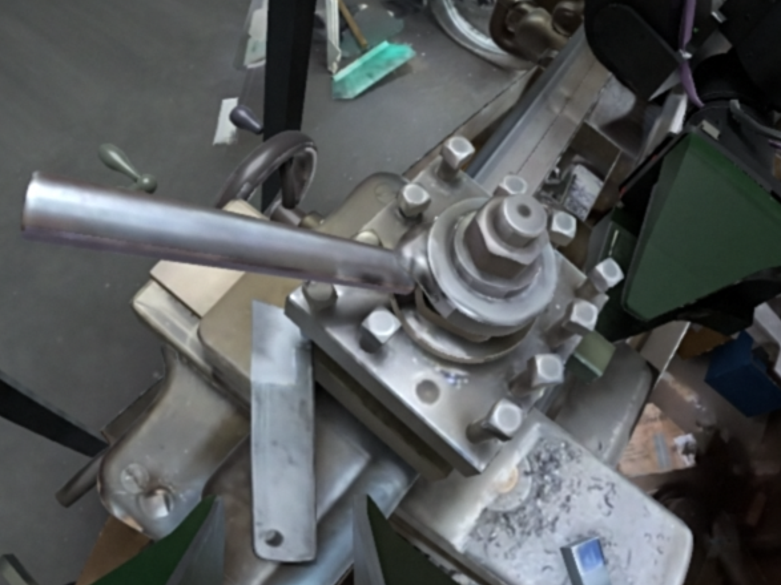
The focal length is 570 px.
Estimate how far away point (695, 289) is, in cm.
18.7
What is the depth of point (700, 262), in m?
0.189
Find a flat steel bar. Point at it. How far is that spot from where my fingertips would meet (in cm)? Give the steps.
Where the fingertips would meet: at (291, 533), depth ~ 16.3 cm
Flat steel bar: at (281, 508), depth ~ 18.4 cm
Ahead = object depth - fingertip depth = 18.4 - 16.3 = 2.1 cm
Right of the fingertips ~ -0.4 cm
Down from the fingertips ~ 0.0 cm
Distance = sqrt(ahead**2 + right**2 + down**2) = sqrt(2.1**2 + (-0.4)**2 + 0.0**2) = 2.1 cm
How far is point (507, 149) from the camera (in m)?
0.373
